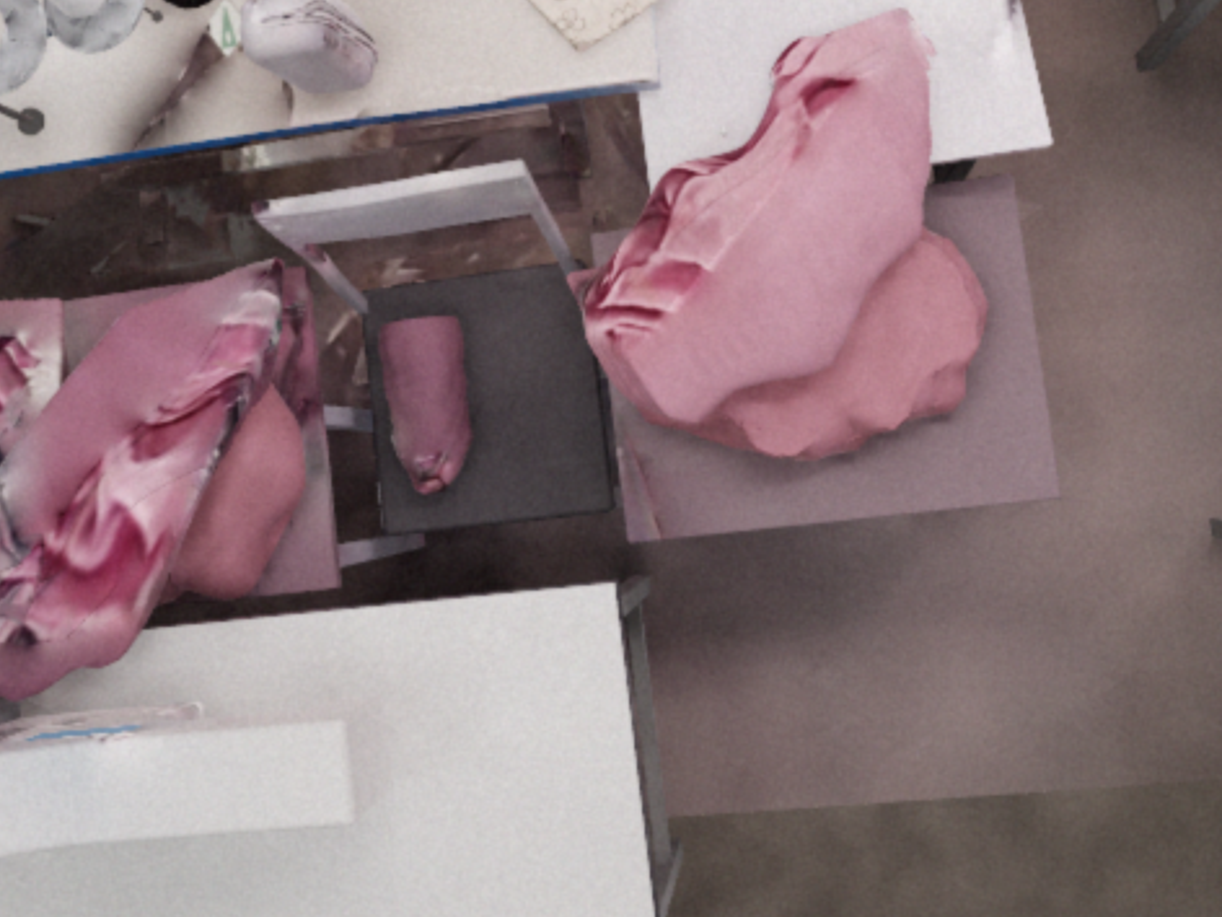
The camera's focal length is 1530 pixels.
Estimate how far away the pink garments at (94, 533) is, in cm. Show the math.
Actual span ≈ 44.9 cm
Endpoints: (42, 691), (151, 363)
Span in pixels = √((151 − 42)² + (691 − 363)²) = 346 px
Depth = focal length × actual span / span in pixels = 1530 × 44.9 / 346 = 198.5 cm
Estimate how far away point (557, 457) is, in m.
2.263
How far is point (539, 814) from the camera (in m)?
1.926
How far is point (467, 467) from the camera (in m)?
2.290
